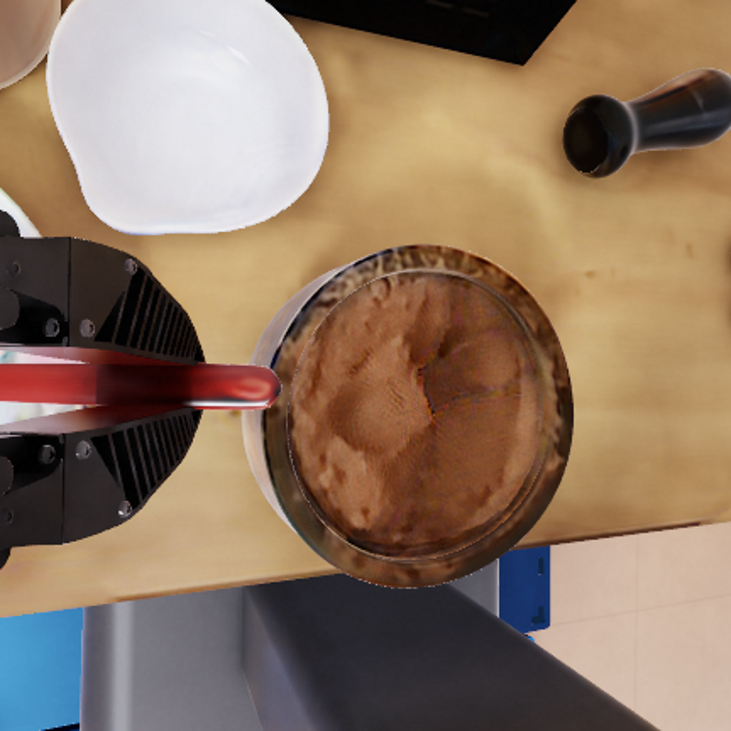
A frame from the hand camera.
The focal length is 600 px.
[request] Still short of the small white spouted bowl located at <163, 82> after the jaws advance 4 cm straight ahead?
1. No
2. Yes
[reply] 2.
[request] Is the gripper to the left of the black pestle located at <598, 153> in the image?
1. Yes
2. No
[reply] 1.
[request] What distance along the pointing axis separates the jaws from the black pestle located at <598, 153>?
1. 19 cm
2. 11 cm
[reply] 1.
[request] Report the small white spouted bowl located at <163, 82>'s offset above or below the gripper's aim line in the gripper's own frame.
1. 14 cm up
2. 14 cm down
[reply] 1.
